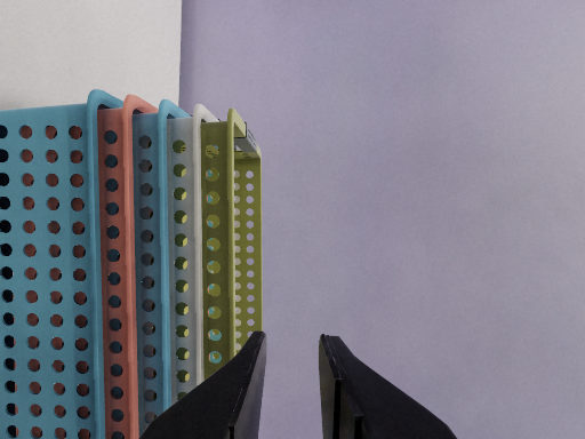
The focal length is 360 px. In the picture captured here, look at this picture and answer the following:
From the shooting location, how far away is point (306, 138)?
64.5 centimetres

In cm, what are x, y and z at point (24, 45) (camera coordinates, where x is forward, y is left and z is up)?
(27.1, 20.3, 13.2)

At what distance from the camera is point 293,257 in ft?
2.084

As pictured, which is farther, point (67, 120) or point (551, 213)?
point (551, 213)

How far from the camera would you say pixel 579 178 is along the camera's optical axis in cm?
63.3

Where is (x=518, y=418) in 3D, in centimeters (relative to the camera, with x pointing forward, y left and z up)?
(61.3, -38.6, -34.1)

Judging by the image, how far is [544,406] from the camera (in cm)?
61.3

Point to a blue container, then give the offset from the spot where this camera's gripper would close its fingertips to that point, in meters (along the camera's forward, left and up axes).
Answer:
(11,183), offset (0.060, 0.177, 0.090)

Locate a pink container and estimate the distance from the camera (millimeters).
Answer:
[105,124], 224 millimeters

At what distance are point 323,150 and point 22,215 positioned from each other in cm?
49.0

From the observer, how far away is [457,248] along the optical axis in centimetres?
63.0

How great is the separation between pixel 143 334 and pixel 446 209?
0.554 m

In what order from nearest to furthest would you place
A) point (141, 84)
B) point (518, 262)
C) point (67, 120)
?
point (67, 120), point (141, 84), point (518, 262)

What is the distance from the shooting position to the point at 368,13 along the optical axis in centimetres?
65.4

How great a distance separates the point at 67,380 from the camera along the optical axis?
0.756 feet

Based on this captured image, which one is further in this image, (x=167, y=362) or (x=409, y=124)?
(x=409, y=124)

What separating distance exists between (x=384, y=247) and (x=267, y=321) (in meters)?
0.244

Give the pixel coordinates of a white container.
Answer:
(193, 277)

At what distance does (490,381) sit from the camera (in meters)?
0.618

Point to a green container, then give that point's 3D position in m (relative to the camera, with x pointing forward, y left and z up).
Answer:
(250, 156), at (0.402, 0.047, 0.071)

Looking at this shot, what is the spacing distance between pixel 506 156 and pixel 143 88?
23.86 inches
